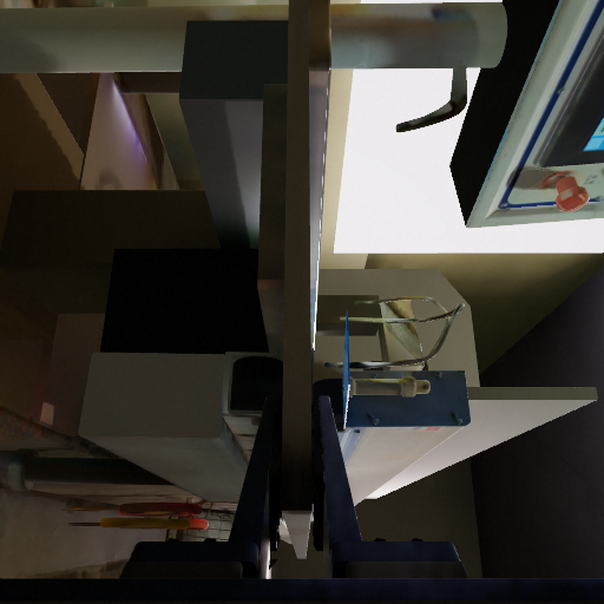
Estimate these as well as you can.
Measured in 3D, the distance from point x=184, y=245 to the white panel near x=301, y=359 is 0.47 metres.
Measured in 3D, the distance from point x=268, y=434 to point x=501, y=599 is 0.09 metres.
Measured in 3D, the distance from point x=374, y=273 to point x=283, y=182 is 1.69 metres.
Measured in 3D, the distance from point x=389, y=568 to point x=120, y=405 is 0.20 metres.
Weighing the white panel near x=301, y=359 against point x=501, y=599 for camera distance, the nearer is point x=501, y=599.
Between point x=389, y=568 and point x=120, y=405, the one more in the foreground is point x=389, y=568.
In this photo, of point x=184, y=245 and point x=283, y=182, the more distant one is point x=184, y=245.
Judging by eye, point x=268, y=434 is 0.18 metres from the camera.
